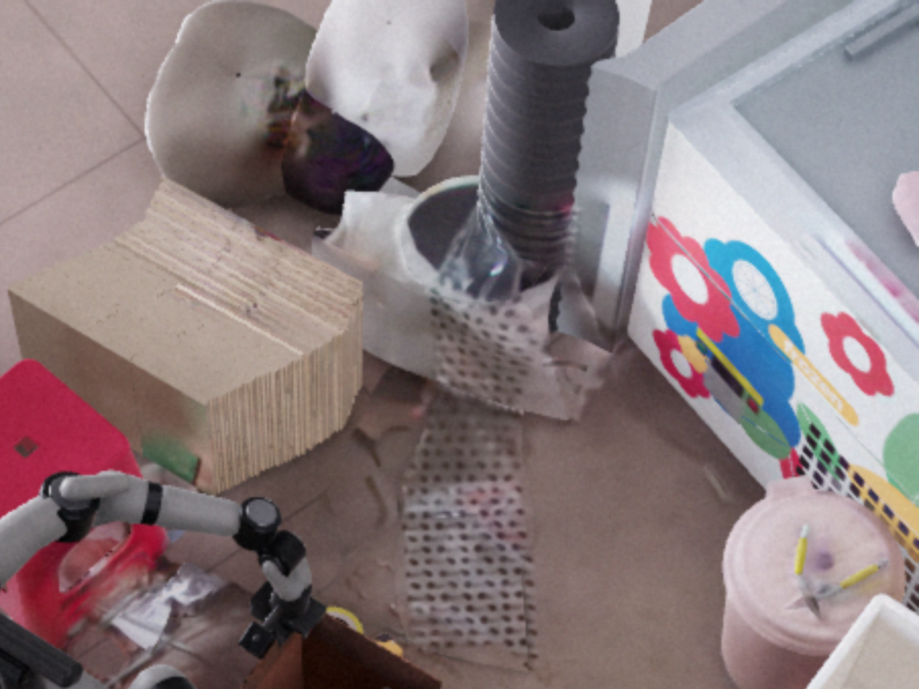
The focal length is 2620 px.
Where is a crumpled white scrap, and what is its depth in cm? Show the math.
Pixel: (190, 588)
Opposite edges: (128, 638), (207, 574)
Size in pixels = √((207 - 128)² + (638 - 574)²) = 102 px
Actual size ≈ 16.8 cm
Depth = focal length × actual size / size in pixels = 2620 × 16.8 / 102 = 431.5 cm
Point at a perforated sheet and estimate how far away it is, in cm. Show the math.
Pixel: (453, 518)
Opposite edges: (399, 524), (533, 530)
Size in pixels = √((533 - 399)² + (530 - 524)²) = 134 px
Actual size ≈ 22.9 cm
Depth = focal length × actual size / size in pixels = 2620 × 22.9 / 134 = 447.7 cm
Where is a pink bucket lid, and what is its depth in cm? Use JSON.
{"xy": [759, 602], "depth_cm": 405.4}
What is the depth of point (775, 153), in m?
3.968
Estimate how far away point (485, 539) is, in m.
4.465
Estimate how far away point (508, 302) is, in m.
4.436
